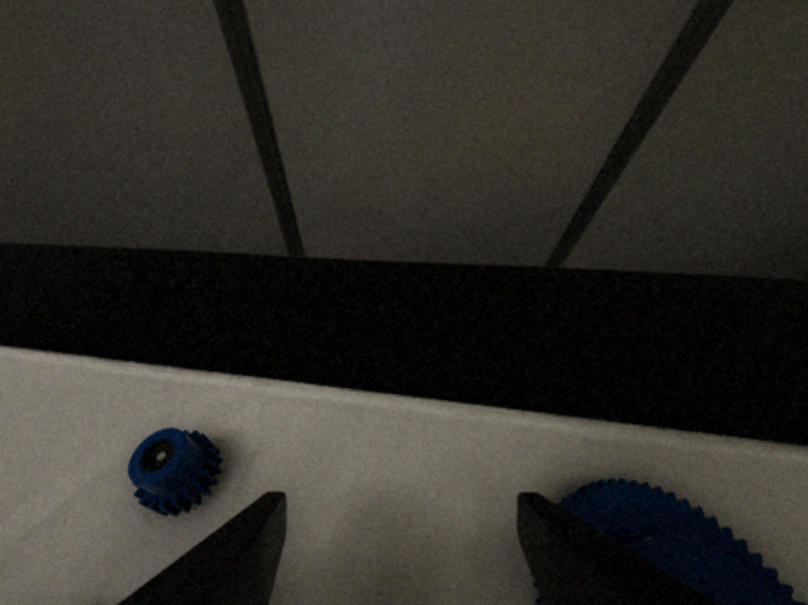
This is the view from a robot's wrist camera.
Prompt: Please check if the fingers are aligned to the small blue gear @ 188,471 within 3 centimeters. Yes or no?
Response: No

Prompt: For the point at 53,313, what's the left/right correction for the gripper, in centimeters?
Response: Left: 17.9 centimeters

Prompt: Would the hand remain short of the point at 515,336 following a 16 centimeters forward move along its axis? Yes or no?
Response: No

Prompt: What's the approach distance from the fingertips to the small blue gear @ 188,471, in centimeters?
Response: 2.2 centimeters

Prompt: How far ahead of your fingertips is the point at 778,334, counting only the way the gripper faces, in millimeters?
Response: 84 millimeters

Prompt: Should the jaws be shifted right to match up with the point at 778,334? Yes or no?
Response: Yes

